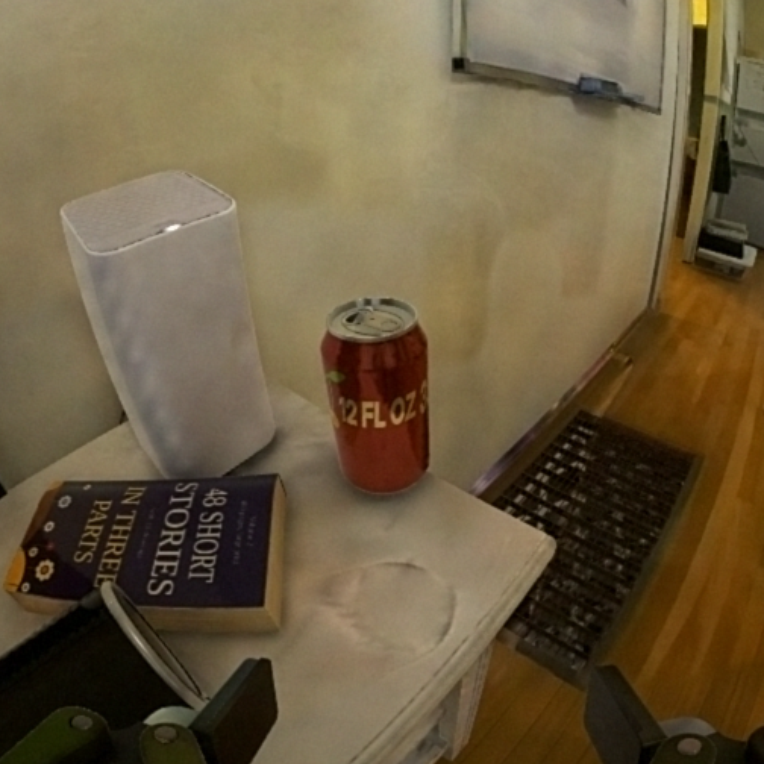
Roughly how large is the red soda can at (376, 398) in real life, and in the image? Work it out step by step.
Physical span ≈ 12.9 cm
Edge pixels: (371, 297), (381, 494)
Span in the image = √((381 - 371)² + (494 - 297)²) = 197 px
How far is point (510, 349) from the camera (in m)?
1.05
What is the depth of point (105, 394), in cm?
38.0
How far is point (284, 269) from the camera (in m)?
0.52
